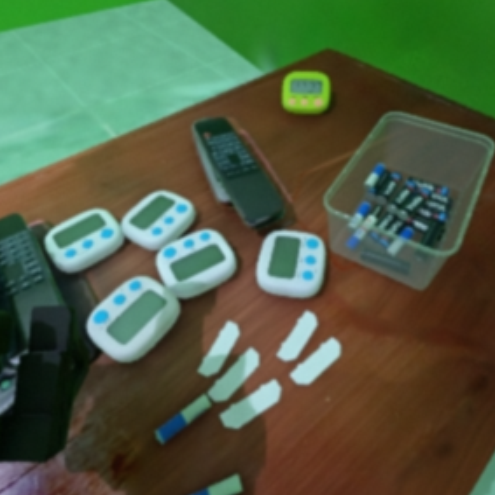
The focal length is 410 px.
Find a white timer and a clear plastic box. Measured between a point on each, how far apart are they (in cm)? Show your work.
White timer: pixel (214, 261), depth ≈ 40.9 cm
Clear plastic box: pixel (415, 153), depth ≈ 51.0 cm
Difference in the image plane ≈ 26.7 cm
Depth difference = 51.0 - 40.9 = 10.1 cm
Total distance = √(difference in the image plane² + depth difference²) = √(26.7² + 10.1²) = 28.5 cm
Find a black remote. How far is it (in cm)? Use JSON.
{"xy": [240, 168], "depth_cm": 48.2}
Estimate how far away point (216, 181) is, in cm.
49.9
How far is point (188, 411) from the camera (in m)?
0.315
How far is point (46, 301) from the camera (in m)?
0.355
